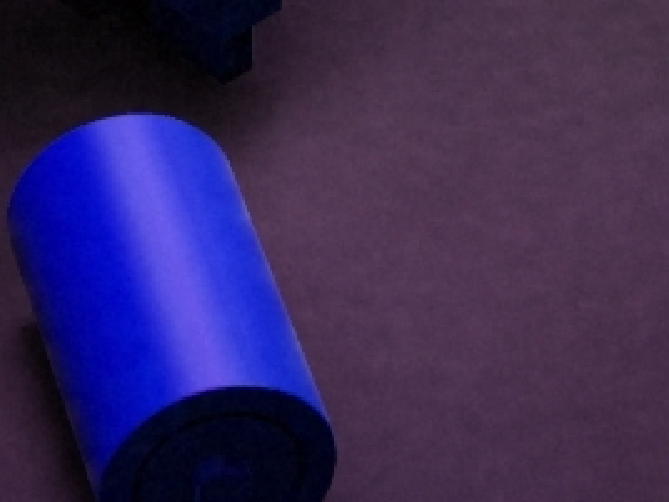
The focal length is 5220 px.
Q: camera to the large blue cylinder at (141, 385) distance pls
Tell me briefly.
A: 69 cm.
Q: Guess how far the surface at (116, 475) is from the lens. Answer in a sentence.
A: Its depth is about 69 cm.
Q: Depth of the surface at (557, 285) from the viewer? Tell me briefly.
A: About 75 cm from the camera.
Q: What is the distance between the camera and the surface at (41, 415)? Tell me briefly.
A: About 73 cm from the camera.
Q: Depth estimate for the surface at (98, 278), please. Answer in a sentence.
A: The depth is 71 cm.
Q: The surface at (23, 318) is how far from the camera? Tell me briefly.
A: Depth: 74 cm.
